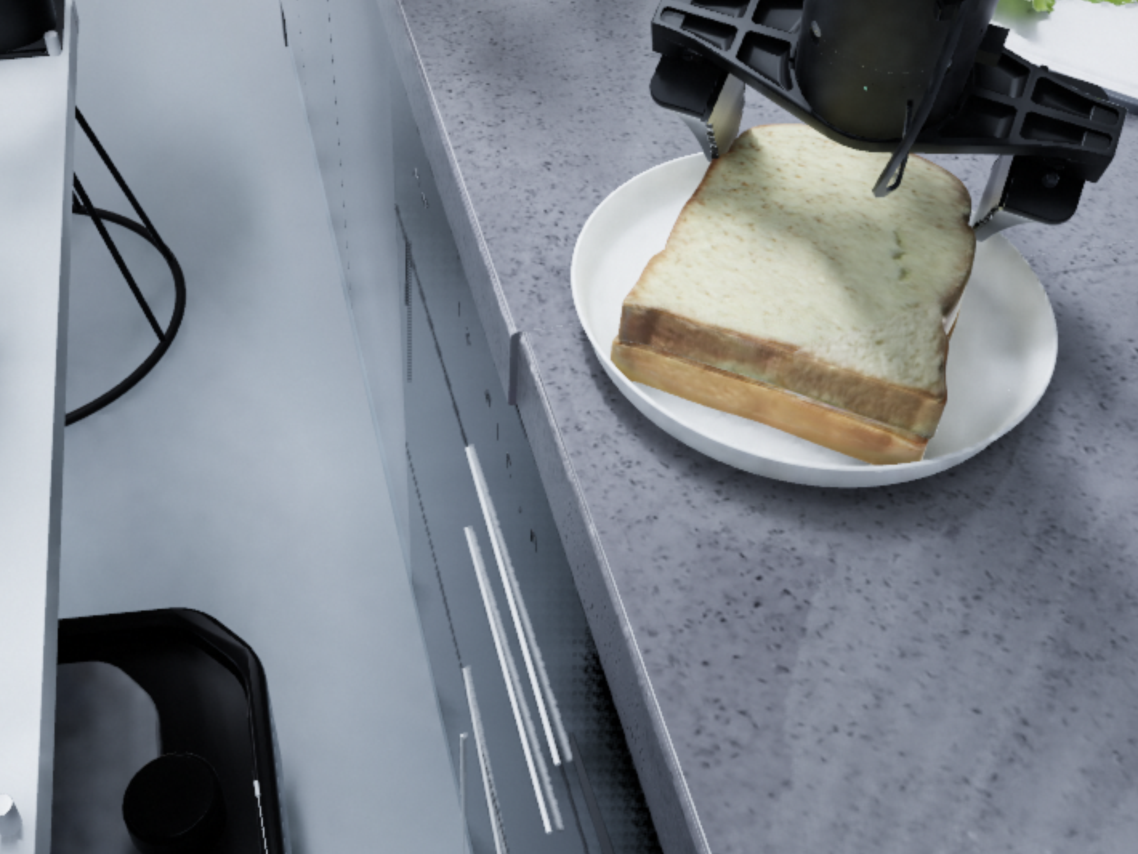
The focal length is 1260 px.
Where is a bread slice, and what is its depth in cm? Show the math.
Pixel: (810, 228)
Edge pixels: (677, 217), (959, 308)
Apparent size = √((959 - 677)² + (308 - 217)²) = 296 px
Actual size ≈ 10.6 cm
Distance from the camera = focal length × actual size / apparent size = 1260 × 10.6 / 296 = 45.1 cm
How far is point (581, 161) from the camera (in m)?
0.566
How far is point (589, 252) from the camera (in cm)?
49.2
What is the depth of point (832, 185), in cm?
49.2
